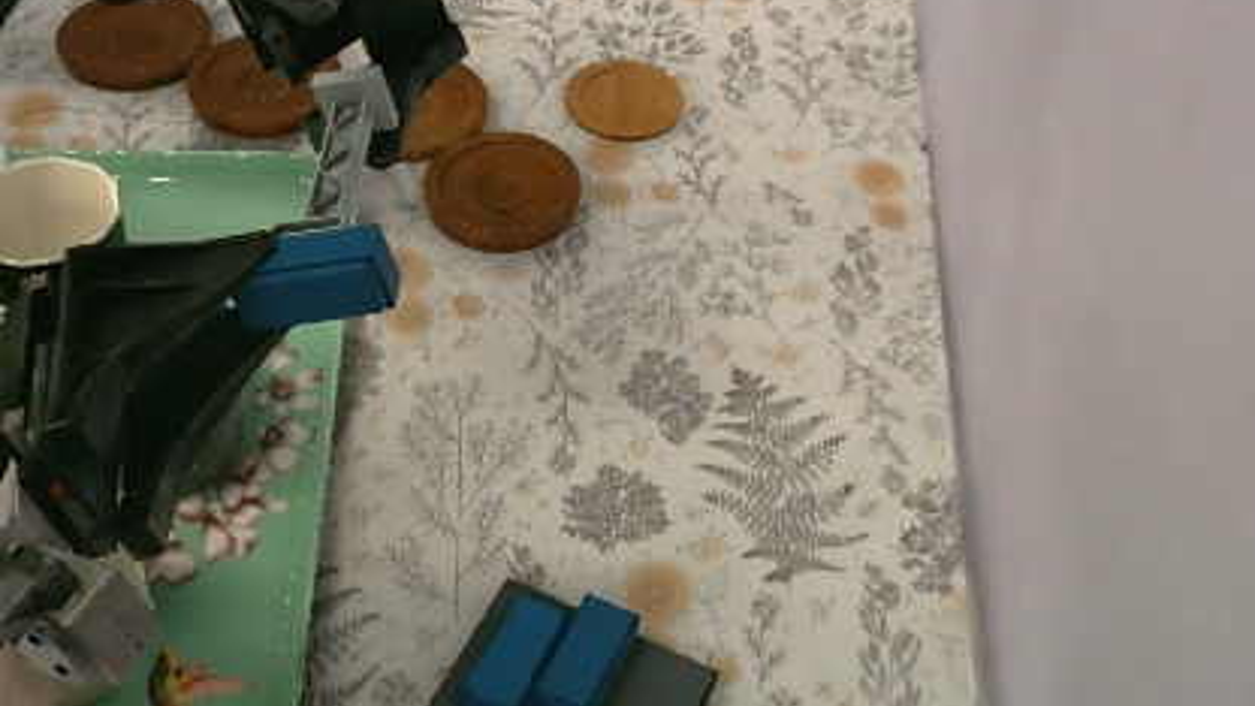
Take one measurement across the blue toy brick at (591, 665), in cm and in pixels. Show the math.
Actual size ≈ 3.5 cm
Opposite edges: (555, 646), (615, 678)
Size in the image = √((615 − 555)² + (678 − 646)²) = 68 px
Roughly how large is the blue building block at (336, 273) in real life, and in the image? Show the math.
Actual size ≈ 6.2 cm
Opposite edges: (241, 288), (396, 265)
Size in the image = √((396 − 241)² + (288 − 265)²) = 157 px
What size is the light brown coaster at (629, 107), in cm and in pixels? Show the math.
Actual size ≈ 9.1 cm
Opposite edges: (564, 101), (684, 101)
Size in the image = 684 − 564 = 120 px
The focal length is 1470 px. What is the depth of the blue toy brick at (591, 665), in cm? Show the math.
Distance = focal length × actual size ÷ size in the image = 1470 × 3.5 ÷ 68 = 75.7 cm
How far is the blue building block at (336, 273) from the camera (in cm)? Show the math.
Distance = focal length × actual size ÷ size in the image = 1470 × 6.2 ÷ 157 = 58.1 cm
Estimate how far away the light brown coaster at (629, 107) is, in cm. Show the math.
Distance = focal length × actual size ÷ size in the image = 1470 × 9.1 ÷ 120 = 111.5 cm
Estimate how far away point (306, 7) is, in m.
0.66
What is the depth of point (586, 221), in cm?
103.3
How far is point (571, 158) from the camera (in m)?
1.08
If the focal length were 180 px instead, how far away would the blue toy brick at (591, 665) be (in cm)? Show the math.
Distance = focal length × actual size ÷ size in the image = 180 × 3.5 ÷ 68 = 9.3 cm
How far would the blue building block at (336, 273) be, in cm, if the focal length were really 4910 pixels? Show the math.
Distance = focal length × actual size ÷ size in the image = 4910 × 6.2 ÷ 157 = 193.9 cm
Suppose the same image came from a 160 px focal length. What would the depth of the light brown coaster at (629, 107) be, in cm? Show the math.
Distance = focal length × actual size ÷ size in the image = 160 × 9.1 ÷ 120 = 12.1 cm
